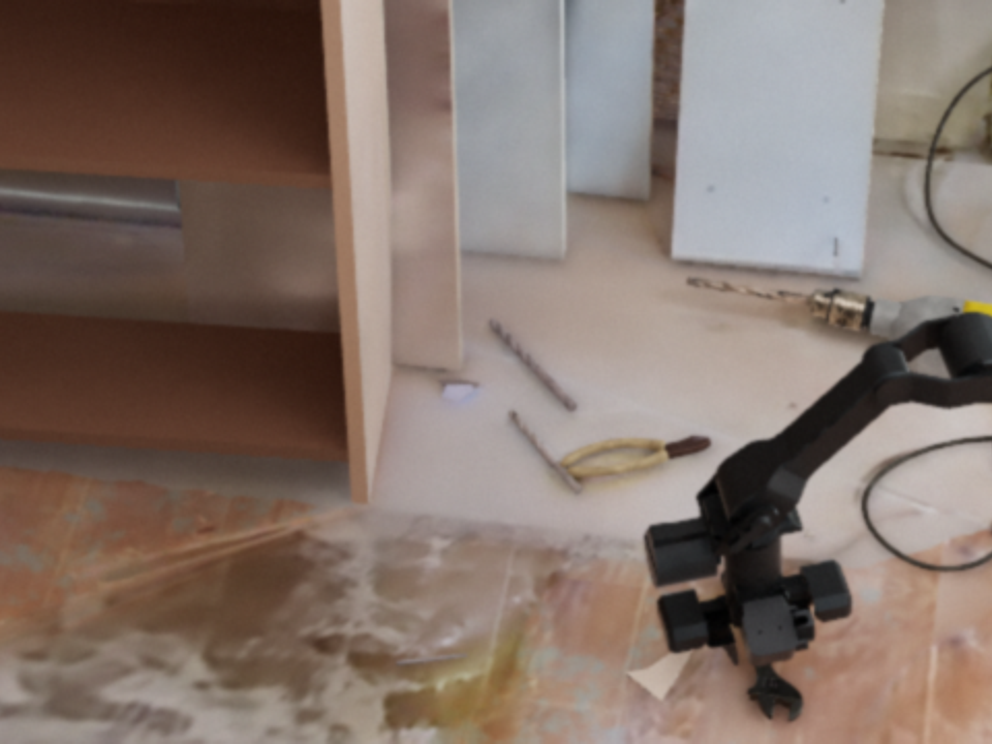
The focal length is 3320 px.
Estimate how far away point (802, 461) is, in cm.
311.4
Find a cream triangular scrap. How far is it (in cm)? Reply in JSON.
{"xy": [654, 676], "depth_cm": 333.6}
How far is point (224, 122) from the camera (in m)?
3.221
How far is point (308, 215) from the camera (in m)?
3.551
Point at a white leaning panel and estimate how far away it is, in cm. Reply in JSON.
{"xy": [778, 209], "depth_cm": 370.6}
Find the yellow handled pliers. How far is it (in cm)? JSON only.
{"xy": [647, 461], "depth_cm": 352.5}
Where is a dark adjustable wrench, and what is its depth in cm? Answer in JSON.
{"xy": [780, 695], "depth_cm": 330.8}
